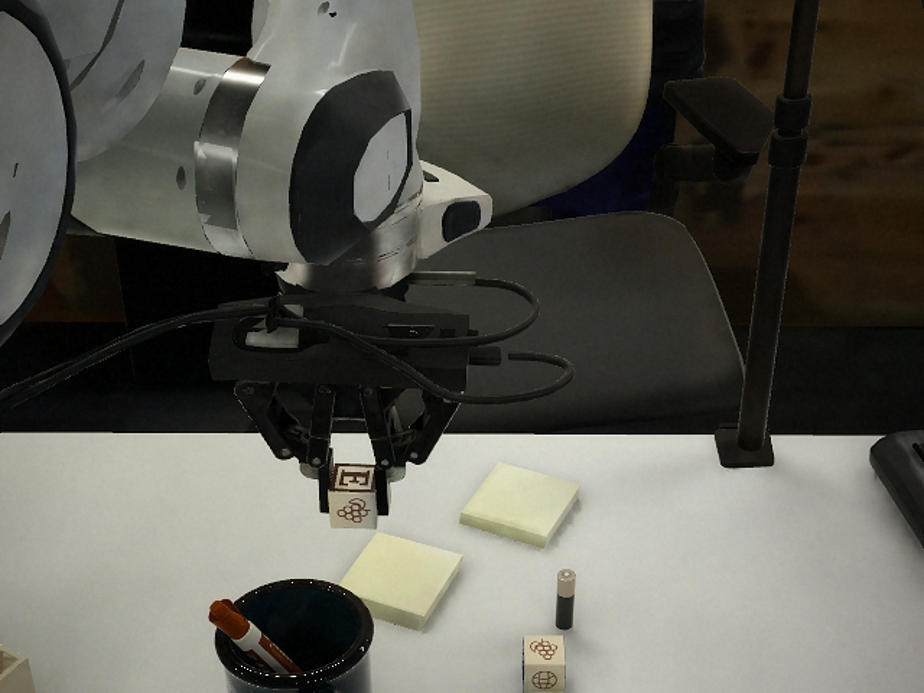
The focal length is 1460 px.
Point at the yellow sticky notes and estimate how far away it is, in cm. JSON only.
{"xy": [530, 493], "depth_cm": 122.1}
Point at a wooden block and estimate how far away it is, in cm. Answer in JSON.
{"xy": [360, 511], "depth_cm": 90.6}
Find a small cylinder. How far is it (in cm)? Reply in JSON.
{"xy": [563, 585], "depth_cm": 107.5}
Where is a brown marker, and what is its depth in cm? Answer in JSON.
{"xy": [257, 646], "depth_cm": 95.6}
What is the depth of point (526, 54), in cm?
207.8
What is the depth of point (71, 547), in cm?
117.8
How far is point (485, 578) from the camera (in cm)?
114.8
